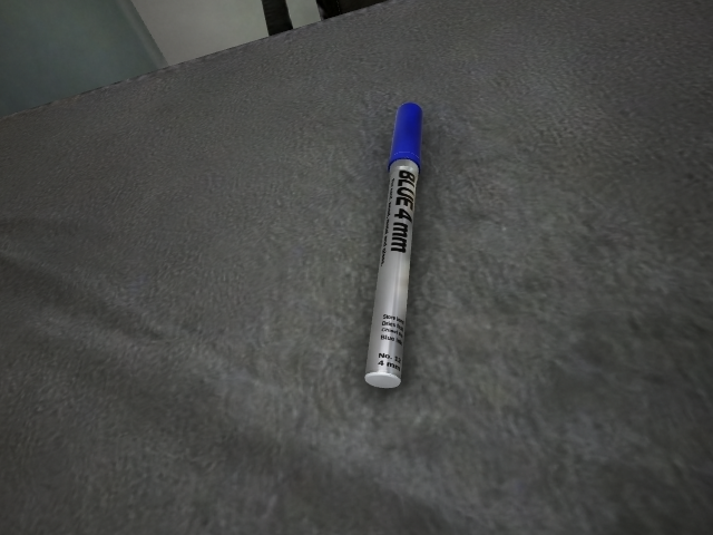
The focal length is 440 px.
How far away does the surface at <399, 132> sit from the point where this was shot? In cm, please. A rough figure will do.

~24 cm

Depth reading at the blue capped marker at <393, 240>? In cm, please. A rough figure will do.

~19 cm

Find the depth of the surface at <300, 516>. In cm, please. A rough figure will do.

~15 cm

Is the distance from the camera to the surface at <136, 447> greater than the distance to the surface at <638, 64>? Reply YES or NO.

NO

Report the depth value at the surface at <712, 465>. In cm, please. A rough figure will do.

~13 cm

